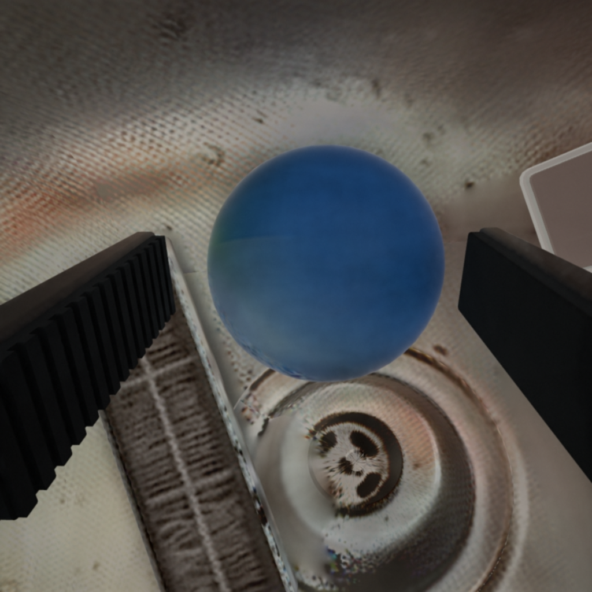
Question: Which is closer: the surface at <237, 506>, the blue ball at pixel <285, 273>?
Answer: the blue ball at pixel <285, 273>

Question: I'd like to know how much farther the surface at <21, 30> is than the surface at <107, 397> from where the camera is.
Answer: about 3.6 cm

Question: The surface at <302, 385> is how far from the camera?
Answer: about 17.0 cm

Question: Say whether the surface at <153, 496> is located less than 11 cm from the camera that shot this. (Y/N)
Answer: N

Question: I'm trying to tell which is farther from the camera, the surface at <112, 568> or the surface at <66, 308>.
Answer: the surface at <112, 568>

Question: How far would I have to move to get from the surface at <21, 30> to the blue ball at pixel <285, 273> in a straight line?
Answer: about 9.5 cm

